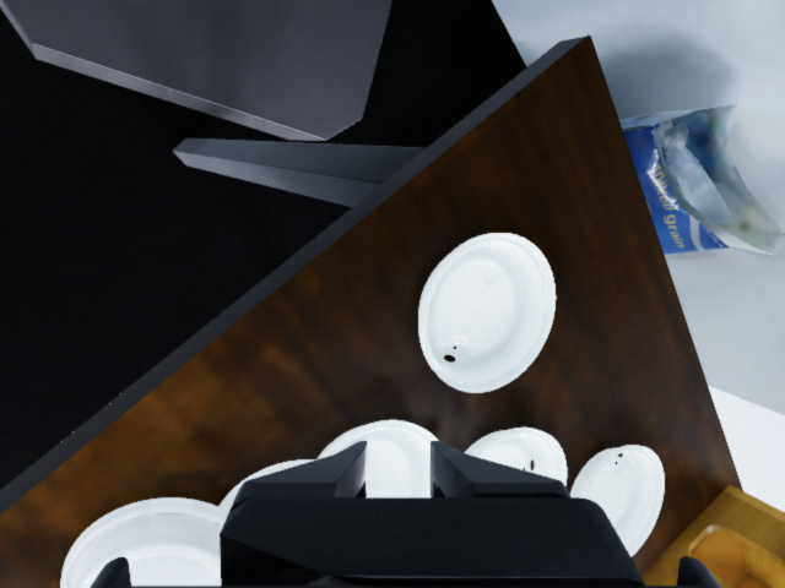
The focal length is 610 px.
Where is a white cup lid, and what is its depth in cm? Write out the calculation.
Pixel: (492, 335)
Edge pixels: (486, 234), (486, 391)
Size in the image = 391 - 234 = 157 px
Real size ≈ 9.1 cm
Depth = focal length · real size / size in the image = 610 · 9.1 / 157 = 35.4 cm
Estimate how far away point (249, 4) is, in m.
1.024
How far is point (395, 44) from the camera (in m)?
1.412
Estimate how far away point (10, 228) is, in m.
1.133
